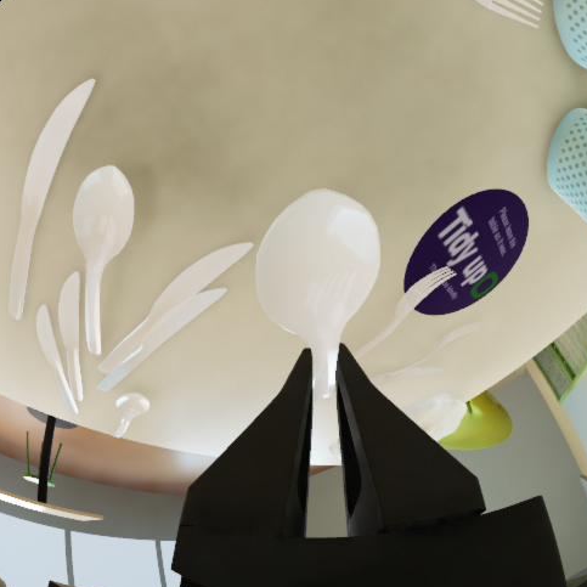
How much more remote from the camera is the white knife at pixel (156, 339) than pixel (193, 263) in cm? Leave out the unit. 3.3
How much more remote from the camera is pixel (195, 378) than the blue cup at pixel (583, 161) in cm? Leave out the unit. 12.6
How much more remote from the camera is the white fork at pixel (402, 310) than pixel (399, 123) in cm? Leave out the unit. 9.3
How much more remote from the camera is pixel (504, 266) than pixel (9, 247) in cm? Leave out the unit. 9.5
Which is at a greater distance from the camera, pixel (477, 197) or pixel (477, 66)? pixel (477, 197)
